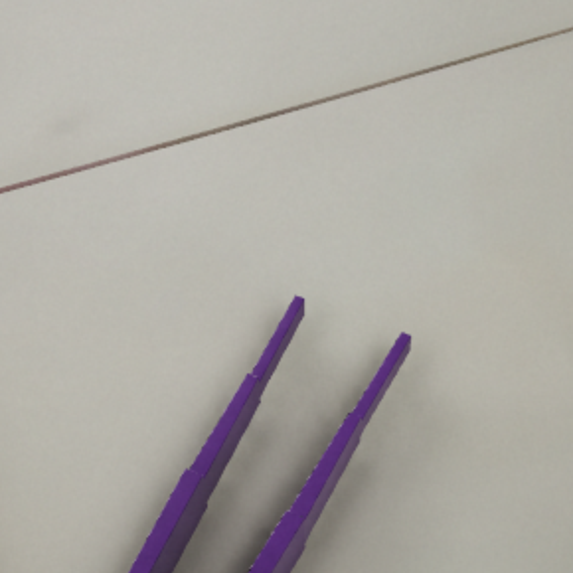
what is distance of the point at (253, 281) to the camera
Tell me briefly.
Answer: Estimated at 254 mm.
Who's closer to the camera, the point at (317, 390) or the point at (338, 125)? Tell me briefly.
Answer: The point at (317, 390) is closer to the camera.
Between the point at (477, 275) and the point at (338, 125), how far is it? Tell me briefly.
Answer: Estimated: 59 mm.
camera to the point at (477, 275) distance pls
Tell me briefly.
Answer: Estimated at 253 mm.
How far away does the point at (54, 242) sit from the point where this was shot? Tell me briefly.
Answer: Somewhere near 264 mm.
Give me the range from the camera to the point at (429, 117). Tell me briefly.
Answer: The depth is 288 mm.
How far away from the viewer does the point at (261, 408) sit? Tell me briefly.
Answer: Depth: 231 mm.
